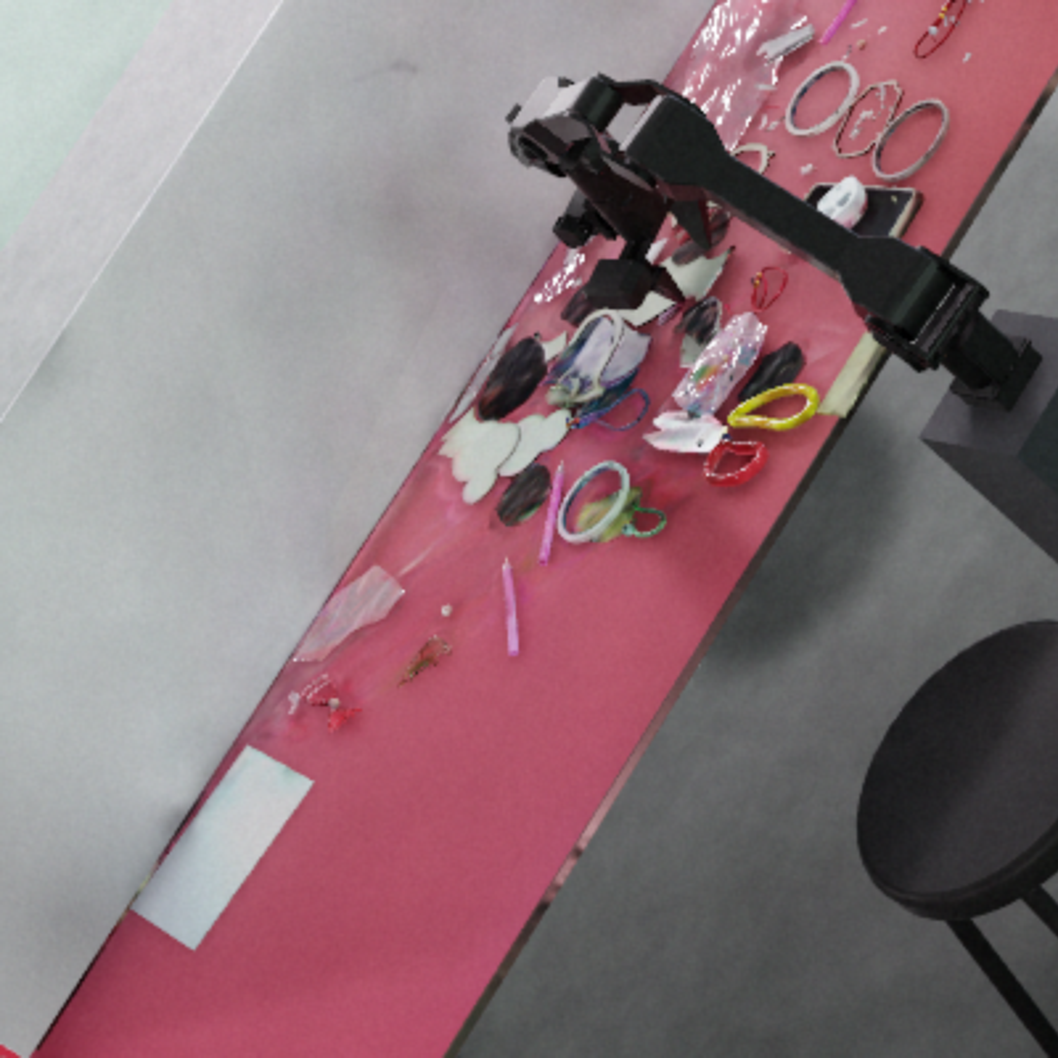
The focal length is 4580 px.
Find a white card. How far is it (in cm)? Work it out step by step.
Position in the image: (236, 800)
Endpoints: (161, 929), (280, 764)
Size in pixels = sqrt((280 - 161)**2 + (929 - 764)**2) = 203 px
Real size ~ 19.5 cm
Depth = focal length * real size / size in pixels = 4580 * 19.5 / 203 = 440.0 cm
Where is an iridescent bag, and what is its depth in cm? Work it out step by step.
Position in the image: (699, 384)
Endpoints: (687, 409), (757, 320)
Size in pixels = sqrt((757 - 687)**2 + (409 - 320)**2) = 113 px
Real size ~ 10.8 cm
Depth = focal length * real size / size in pixels = 4580 * 10.8 / 113 = 437.7 cm
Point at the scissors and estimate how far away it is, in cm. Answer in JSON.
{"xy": [694, 435], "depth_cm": 428.5}
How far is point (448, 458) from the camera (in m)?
4.569
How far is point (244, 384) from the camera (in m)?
4.469
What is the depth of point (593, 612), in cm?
424.0
